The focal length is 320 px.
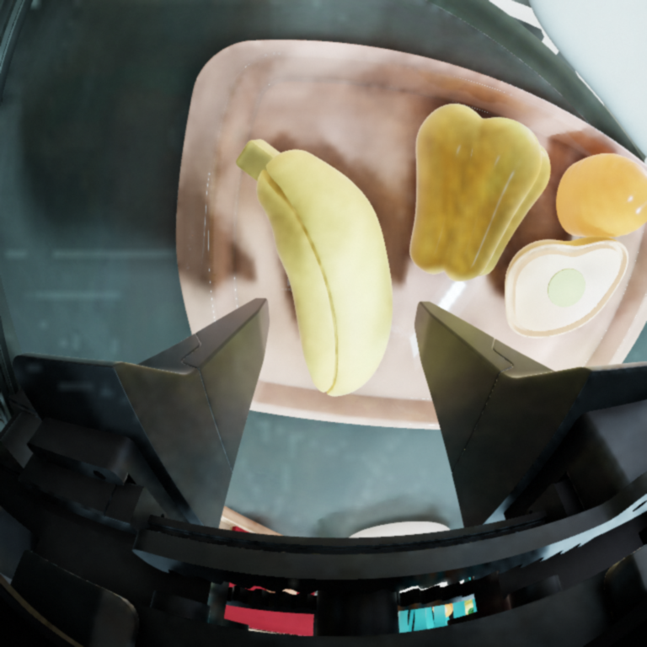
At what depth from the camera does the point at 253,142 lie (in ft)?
0.257

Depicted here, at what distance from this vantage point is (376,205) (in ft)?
0.339

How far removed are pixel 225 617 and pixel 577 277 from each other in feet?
0.964

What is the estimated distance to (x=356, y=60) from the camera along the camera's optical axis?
0.070m

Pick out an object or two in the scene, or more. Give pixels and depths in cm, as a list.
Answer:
- halved fruit (542,298): 9.9 cm
- small orange fruit (596,210): 7.5 cm
- yellow toy food (475,218): 8.4 cm
- yellow banana (312,203): 7.7 cm

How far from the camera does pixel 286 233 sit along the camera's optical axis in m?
0.082

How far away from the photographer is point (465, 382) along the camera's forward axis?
0.073 metres

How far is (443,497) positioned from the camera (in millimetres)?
214

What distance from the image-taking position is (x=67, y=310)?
13.3 centimetres

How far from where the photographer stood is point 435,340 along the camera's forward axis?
90 millimetres

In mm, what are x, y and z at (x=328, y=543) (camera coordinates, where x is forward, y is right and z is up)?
(40, 1, -33)

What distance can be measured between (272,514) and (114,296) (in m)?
0.210

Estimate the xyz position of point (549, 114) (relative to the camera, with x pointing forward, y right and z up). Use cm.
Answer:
(7.1, 7.4, 6.9)

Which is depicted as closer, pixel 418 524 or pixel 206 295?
pixel 206 295

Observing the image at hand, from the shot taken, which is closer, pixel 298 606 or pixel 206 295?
pixel 298 606

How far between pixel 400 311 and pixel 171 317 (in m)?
0.099

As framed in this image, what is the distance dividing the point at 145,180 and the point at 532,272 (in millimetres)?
146
